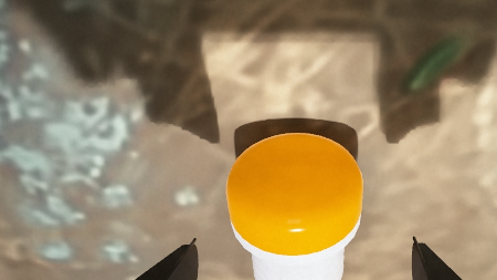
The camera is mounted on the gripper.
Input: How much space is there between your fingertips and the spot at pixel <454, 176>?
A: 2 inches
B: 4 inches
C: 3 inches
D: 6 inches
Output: A
